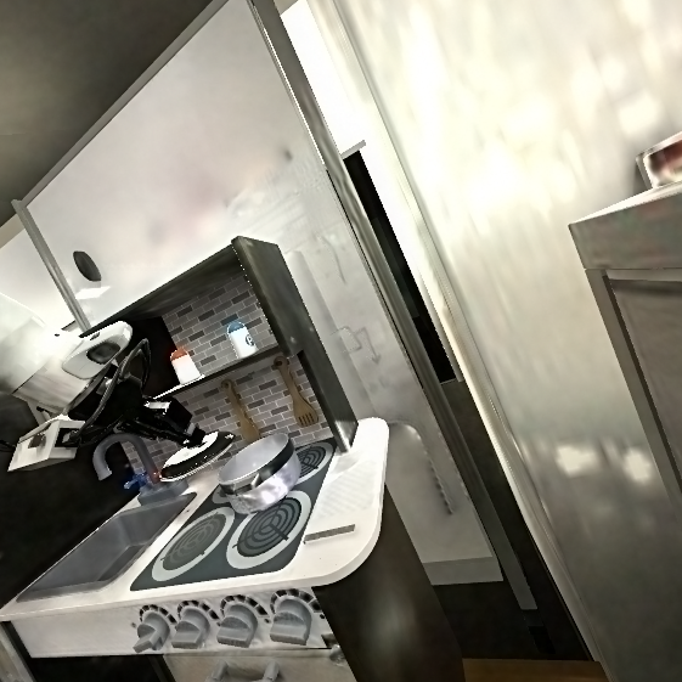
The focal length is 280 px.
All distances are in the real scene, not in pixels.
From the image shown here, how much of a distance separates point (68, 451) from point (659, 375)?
528 millimetres

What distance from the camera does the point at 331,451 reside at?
49.7 centimetres

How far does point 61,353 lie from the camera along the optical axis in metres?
0.307

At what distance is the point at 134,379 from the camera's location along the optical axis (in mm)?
379

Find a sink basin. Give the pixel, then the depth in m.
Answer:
(85,575), 0.532 m

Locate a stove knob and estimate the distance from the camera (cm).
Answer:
(240, 619), 31.7 cm

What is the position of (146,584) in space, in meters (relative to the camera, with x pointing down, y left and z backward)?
(0.311, 0.255, -0.365)

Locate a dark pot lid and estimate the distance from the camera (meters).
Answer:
(176,468), 0.408 meters

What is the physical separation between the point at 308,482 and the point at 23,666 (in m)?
0.578

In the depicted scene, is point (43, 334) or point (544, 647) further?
point (544, 647)

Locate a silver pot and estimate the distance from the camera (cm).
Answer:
(263,461), 51.6 cm

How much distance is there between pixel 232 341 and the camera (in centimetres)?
43.6

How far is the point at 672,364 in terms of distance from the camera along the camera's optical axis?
22.1 centimetres

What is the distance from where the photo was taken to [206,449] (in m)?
0.429

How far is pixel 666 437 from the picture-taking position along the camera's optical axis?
26.5 cm

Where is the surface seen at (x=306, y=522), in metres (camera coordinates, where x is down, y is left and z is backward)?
(0.219, 0.046, -0.354)

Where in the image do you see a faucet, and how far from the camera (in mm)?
(139, 445), 589 mm

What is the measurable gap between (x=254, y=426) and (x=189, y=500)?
175 millimetres

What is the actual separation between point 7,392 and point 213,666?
0.420 m

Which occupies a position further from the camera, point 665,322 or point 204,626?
point 204,626

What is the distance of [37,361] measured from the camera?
29.1 centimetres

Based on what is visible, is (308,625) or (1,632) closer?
(308,625)
